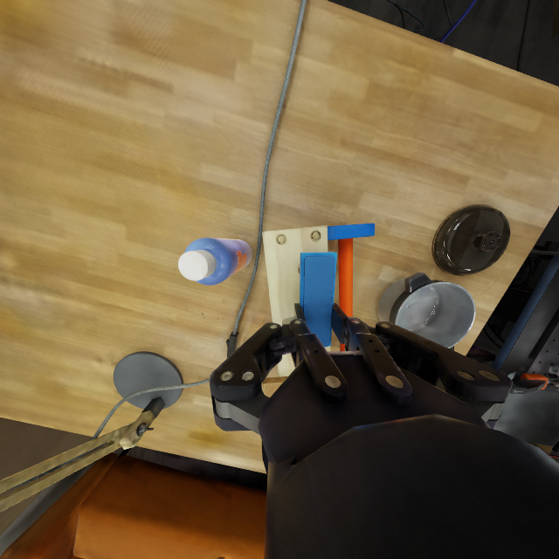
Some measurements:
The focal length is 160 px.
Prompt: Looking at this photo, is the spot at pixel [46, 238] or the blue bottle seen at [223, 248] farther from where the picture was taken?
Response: The spot at pixel [46, 238].

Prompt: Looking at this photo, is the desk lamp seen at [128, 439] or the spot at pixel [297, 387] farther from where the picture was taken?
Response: The desk lamp seen at [128, 439].

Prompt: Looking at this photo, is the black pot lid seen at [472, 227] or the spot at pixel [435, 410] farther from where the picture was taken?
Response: The black pot lid seen at [472, 227].

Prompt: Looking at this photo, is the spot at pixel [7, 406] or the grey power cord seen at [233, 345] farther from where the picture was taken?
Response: The spot at pixel [7, 406].

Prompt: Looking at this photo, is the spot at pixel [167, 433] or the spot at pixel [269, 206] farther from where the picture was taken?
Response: The spot at pixel [167, 433].

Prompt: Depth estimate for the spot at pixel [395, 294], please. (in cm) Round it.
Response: About 28cm.

